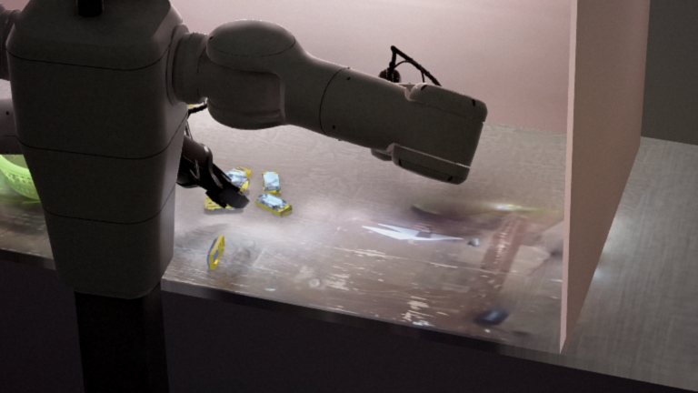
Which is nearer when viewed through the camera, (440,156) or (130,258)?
(440,156)

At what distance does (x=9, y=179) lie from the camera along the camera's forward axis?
3902mm

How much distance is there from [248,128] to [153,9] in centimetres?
19.9

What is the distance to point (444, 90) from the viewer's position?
118.54 inches

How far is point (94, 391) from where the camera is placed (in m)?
3.461

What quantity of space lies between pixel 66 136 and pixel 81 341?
0.370 meters

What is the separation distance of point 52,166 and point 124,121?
0.139m

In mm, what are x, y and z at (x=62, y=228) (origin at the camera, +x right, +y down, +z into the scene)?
(-389, 44, 3283)

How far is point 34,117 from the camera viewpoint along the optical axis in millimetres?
3177

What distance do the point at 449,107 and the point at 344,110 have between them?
0.139 meters

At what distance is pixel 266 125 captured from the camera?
3.151 meters

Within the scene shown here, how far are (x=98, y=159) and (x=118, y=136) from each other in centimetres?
5.0

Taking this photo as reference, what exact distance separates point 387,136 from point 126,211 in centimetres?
41.2

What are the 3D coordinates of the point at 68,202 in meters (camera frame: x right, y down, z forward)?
(-0.376, 0.008, 3.250)

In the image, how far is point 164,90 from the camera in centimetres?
315.5

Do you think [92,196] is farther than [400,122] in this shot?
Yes

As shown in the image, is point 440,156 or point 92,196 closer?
point 440,156

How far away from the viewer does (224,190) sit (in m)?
3.708

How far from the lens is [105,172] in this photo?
10.500 feet

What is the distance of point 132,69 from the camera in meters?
3.102

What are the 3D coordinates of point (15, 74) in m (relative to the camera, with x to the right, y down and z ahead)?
(-0.434, -0.159, 3.154)
